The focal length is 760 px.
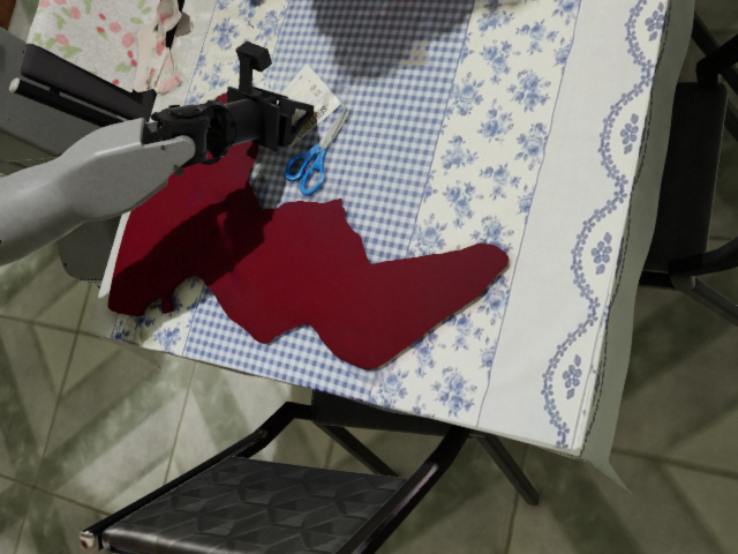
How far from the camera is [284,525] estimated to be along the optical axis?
0.934 metres

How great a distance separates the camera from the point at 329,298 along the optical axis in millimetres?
1043

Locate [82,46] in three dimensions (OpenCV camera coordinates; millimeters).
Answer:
(-486, -390, 1287)

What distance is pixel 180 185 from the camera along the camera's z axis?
47.57 inches

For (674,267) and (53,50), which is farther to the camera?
(53,50)

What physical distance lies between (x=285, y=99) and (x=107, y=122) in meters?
0.421

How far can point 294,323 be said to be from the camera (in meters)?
1.066

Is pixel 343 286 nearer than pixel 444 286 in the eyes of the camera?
No

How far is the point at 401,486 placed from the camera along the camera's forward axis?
3.361 ft

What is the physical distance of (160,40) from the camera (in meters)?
1.317

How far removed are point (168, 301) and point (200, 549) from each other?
0.407 m

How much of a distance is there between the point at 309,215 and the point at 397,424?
457mm

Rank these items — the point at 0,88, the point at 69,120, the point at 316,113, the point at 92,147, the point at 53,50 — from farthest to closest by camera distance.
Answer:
the point at 69,120
the point at 0,88
the point at 53,50
the point at 316,113
the point at 92,147

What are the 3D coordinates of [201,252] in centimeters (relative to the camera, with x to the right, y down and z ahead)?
(-25.6, -3.8, 115.8)

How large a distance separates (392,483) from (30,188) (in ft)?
2.018

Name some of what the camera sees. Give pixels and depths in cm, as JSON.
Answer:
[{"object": "dark red cloth", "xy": [210, 239], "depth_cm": 115.6}, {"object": "blue handled scissors", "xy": [322, 147], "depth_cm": 111.8}]

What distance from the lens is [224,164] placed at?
1.182 m

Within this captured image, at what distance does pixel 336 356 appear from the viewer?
1027 millimetres
